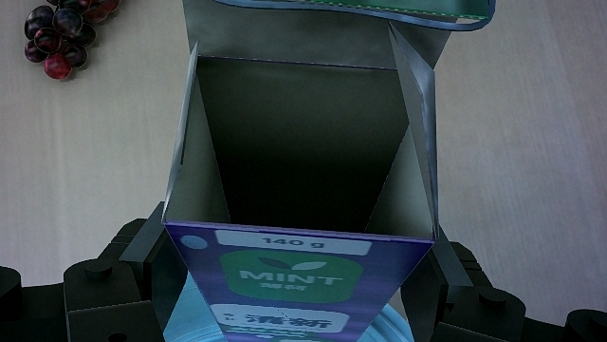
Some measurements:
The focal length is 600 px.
By my estimate, point (510, 210) is 43 centimetres from the camera.
From the viewpoint of this photo, point (137, 193) is 45 centimetres away.
The extra depth of point (137, 157) over point (460, 329) is 36 centimetres.
Point (186, 301) is at a depth of 38 centimetres.
Point (503, 311) appears at a camera distance of 11 centimetres.
The estimated depth of point (336, 225) from the camera is 24 centimetres.
